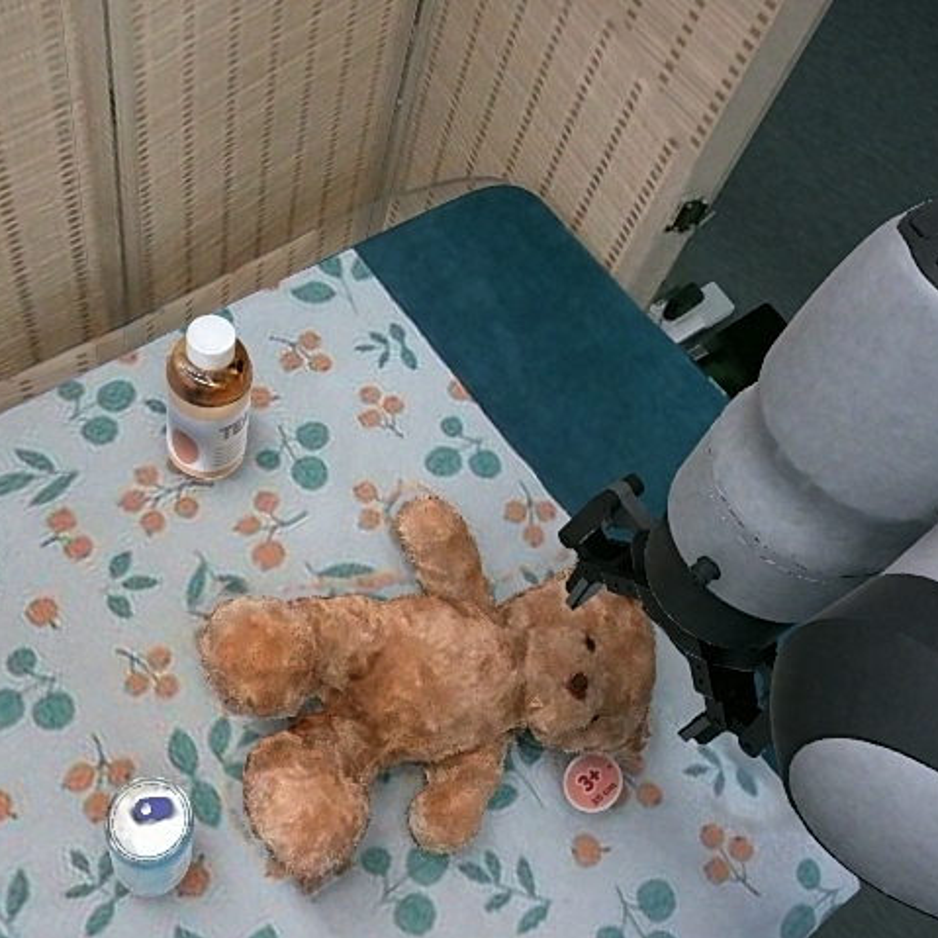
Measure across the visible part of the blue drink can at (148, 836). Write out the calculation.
Real size ≈ 5.5 cm
Edge pixels: (105, 836), (193, 836)
Apparent size = 193 − 105 = 88 px
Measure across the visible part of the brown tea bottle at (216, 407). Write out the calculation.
Real size ≈ 6.6 cm
Edge pixels: (166, 407), (248, 407)
Apparent size = 248 − 166 = 82 px
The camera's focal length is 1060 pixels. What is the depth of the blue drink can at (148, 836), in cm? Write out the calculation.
Depth = focal length × real size ÷ apparent size = 1060 × 5.5 ÷ 88 = 66.2 cm
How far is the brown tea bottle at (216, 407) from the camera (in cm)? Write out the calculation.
Depth = focal length × real size ÷ apparent size = 1060 × 6.6 ÷ 82 = 85.3 cm
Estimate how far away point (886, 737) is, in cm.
27.6
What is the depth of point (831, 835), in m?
0.303
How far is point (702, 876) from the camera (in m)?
0.833
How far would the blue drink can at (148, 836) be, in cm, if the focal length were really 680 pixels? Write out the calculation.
Depth = focal length × real size ÷ apparent size = 680 × 5.5 ÷ 88 = 42.5 cm
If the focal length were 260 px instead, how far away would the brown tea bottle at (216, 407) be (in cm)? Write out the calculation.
Depth = focal length × real size ÷ apparent size = 260 × 6.6 ÷ 82 = 20.9 cm
